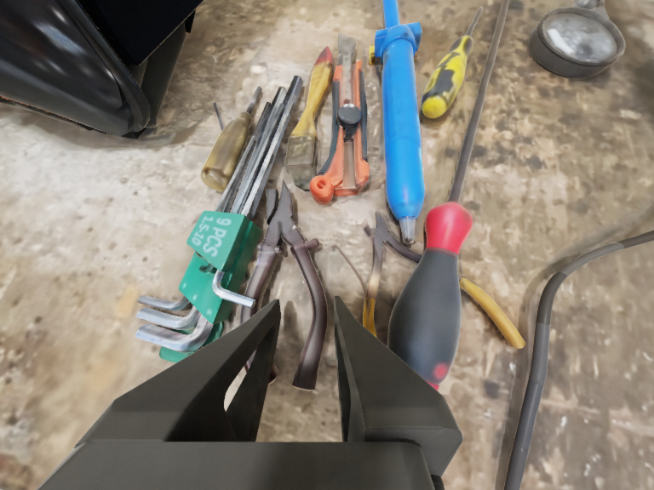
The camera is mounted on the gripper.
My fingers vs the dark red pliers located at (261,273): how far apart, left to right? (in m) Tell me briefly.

From here, 0.030 m to the left.

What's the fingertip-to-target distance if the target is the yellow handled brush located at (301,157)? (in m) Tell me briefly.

0.110 m away.

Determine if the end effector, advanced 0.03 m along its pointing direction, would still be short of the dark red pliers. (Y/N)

N

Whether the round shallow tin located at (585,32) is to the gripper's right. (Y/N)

Y

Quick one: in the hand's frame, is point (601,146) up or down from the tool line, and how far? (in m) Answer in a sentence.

The TCP, moving up or down in the tool frame to center on point (601,146), needs to go 0.089 m up.

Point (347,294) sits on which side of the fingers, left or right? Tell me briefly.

Right, judging by the image.

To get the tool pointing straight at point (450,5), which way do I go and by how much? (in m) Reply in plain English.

0.148 m to the right and 0.232 m up in the end effector's frame.

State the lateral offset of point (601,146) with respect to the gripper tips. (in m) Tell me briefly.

About 0.241 m to the right.

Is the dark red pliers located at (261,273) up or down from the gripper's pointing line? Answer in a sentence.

In gripper coordinates, pointing straight at the dark red pliers located at (261,273) requires the gripper to move up.

